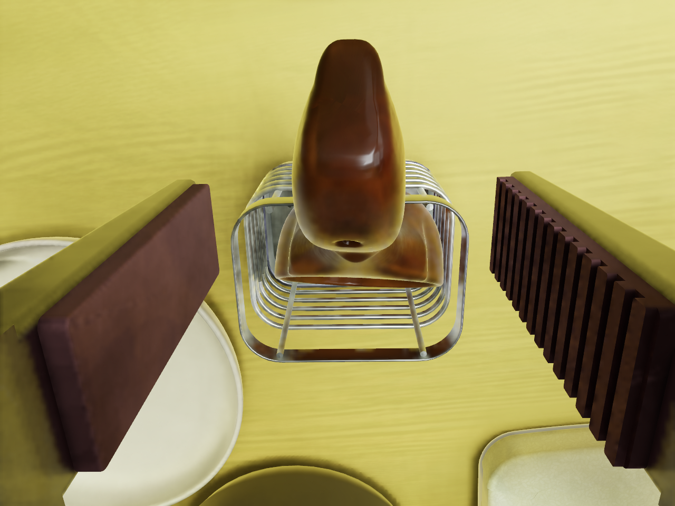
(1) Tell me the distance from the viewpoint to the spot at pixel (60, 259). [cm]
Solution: Somewhere near 6.5 centimeters.
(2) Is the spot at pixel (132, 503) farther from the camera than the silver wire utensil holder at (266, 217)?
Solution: yes
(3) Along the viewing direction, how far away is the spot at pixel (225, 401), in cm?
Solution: The camera is 35.8 centimeters from the spot at pixel (225, 401).
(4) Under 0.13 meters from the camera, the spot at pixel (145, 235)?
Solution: yes
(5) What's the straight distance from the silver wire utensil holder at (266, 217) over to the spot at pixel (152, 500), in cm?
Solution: I'd say 22.4 centimeters.
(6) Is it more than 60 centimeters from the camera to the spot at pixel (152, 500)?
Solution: no
